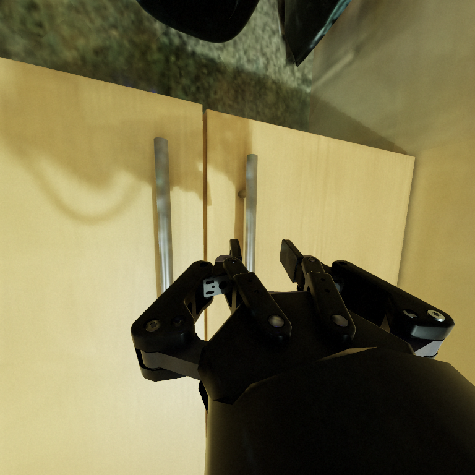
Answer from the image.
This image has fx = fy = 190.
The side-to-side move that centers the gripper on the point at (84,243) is 163 mm left.
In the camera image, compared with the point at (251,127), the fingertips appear lower.
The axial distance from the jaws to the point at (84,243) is 17 mm.
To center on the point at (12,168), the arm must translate left.
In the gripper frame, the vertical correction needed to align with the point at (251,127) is 112 mm up.
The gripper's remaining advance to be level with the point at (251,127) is 101 mm.
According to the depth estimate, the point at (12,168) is 152 mm from the camera.
